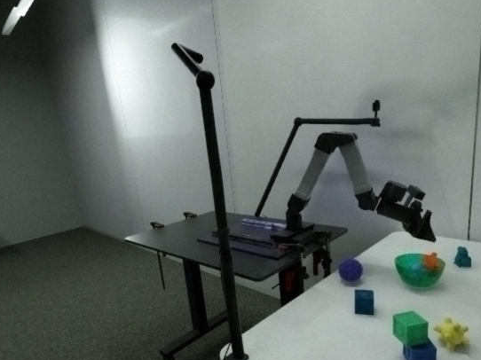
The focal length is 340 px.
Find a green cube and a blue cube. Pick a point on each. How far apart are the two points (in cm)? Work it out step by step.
Green cube: at (415, 325), depth ≈ 75.9 cm
Blue cube: at (416, 355), depth ≈ 76.7 cm
Offset in the image plane ≈ 6.9 cm
Depth offset = 76.7 − 75.9 = 0.8 cm
Distance = √(offset in the image plane² + depth offset²) = √(6.9² + 0.8²) = 6.9 cm
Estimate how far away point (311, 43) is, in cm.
177.7
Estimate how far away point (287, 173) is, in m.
2.11
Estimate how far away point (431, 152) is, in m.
1.50
